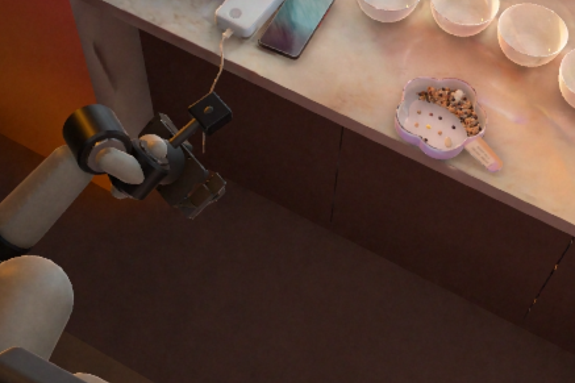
will need to grip the small white bowl at (538, 29), how wide is it
Use meters. Use a full sentence.

The span of the small white bowl at (538, 29) from edge to edge is 0.12 metres.

Could you tell me how far apart the white power bank at (245, 15) and the small white bowl at (538, 29) really are in meters? Use a full sentence.

Between the white power bank at (245, 15) and the small white bowl at (538, 29), the distance is 0.51 metres.

Estimate the distance from the camera to the flower-shaped bowl at (408, 102). Use meters. Use a full sentence.

The photo places the flower-shaped bowl at (408, 102) at a depth of 1.44 metres.

